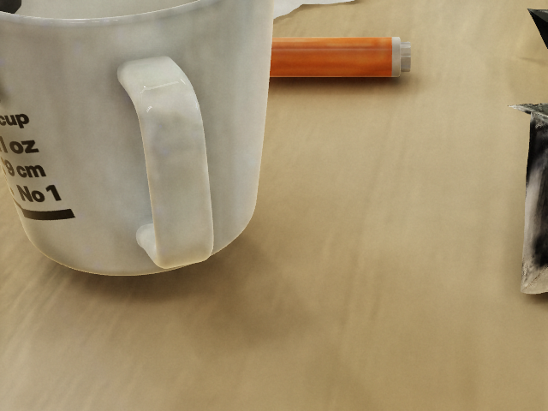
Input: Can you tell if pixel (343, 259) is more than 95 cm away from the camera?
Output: No
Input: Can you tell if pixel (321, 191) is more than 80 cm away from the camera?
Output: No
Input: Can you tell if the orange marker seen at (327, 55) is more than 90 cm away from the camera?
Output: No
